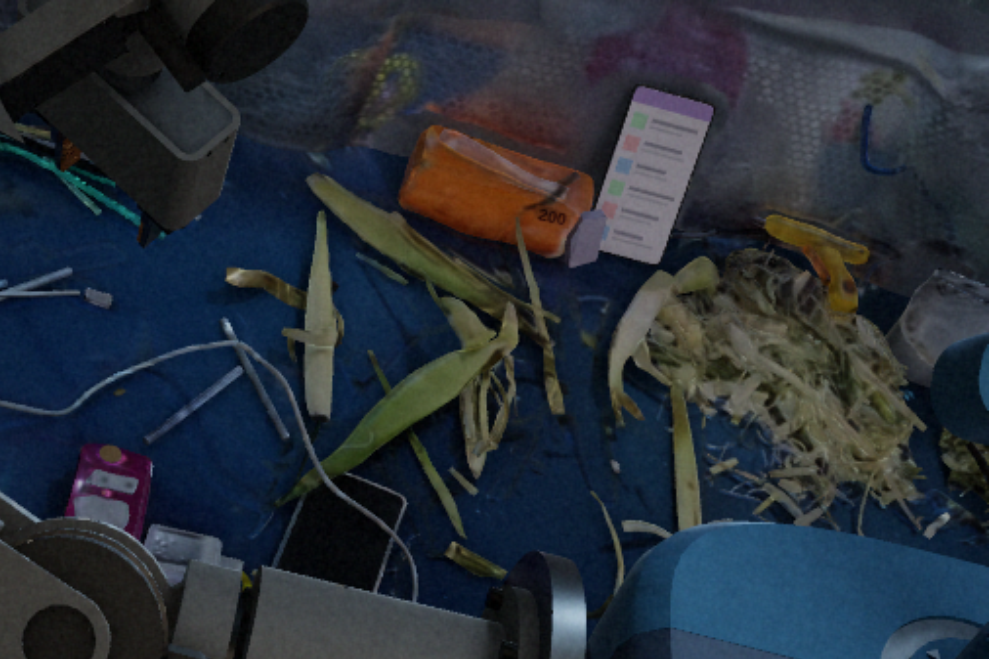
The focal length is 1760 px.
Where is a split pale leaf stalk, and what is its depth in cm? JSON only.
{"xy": [472, 413], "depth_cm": 146.7}
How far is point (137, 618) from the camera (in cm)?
71.6
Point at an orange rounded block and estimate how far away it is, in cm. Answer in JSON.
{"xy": [456, 176], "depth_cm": 158.7}
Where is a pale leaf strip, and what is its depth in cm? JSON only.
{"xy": [683, 444], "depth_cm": 150.4}
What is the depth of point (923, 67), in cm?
155.4
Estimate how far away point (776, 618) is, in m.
0.760
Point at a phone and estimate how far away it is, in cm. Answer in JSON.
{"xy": [657, 169], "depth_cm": 163.2}
